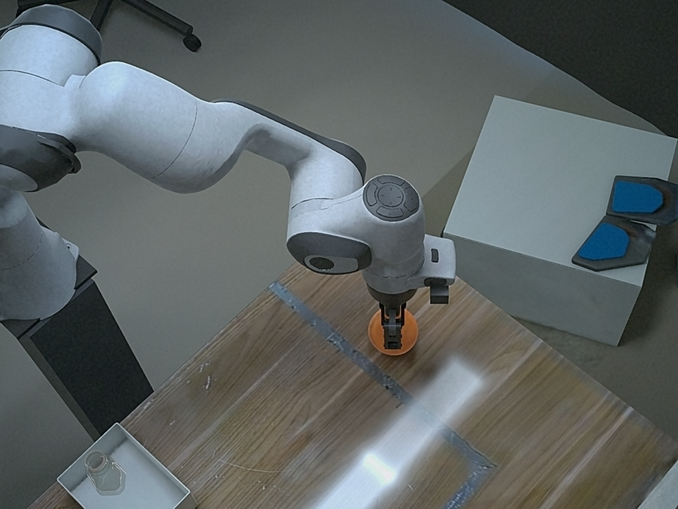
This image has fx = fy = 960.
Please report the distance between the lens and pixel 151,254.
1) 4.6m
2) 2.7m
2

Compute the depth of pixel 280,337 in camera coordinates.
1) 1.6m
2) 3.7m
3) 2.4m
1

Do you think the white box seen at 583,254 or the clear glass bottle seen at 96,466 is closer to the camera?
1) the clear glass bottle
2) the white box
1

Please tell me the depth of pixel 602,104 as seen from the camera.
1) 1.7m
2) 2.9m
2

Is pixel 576,83 more in the foreground than pixel 291,473?
1) No
2) Yes
1

